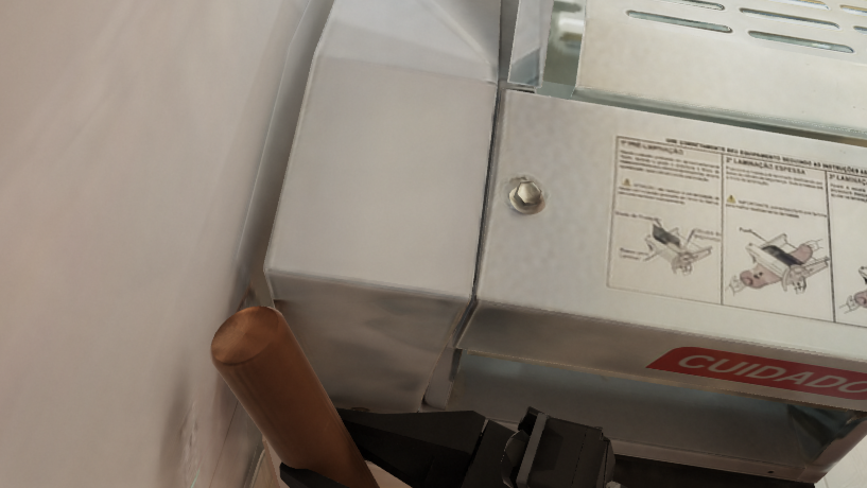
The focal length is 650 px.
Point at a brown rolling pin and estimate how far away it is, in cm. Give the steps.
Location: (253, 336)
Endpoints: (258, 428), (325, 390)
Apparent span = sqrt((325 - 258)^2 + (428 - 390)^2) = 77 px
Physical span ≈ 3.0 cm
Distance from the camera = focal length * physical span / apparent span = 650 * 3.0 / 77 = 25.3 cm
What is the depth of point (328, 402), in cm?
27.7
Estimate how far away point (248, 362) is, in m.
0.237
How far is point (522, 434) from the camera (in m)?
0.219
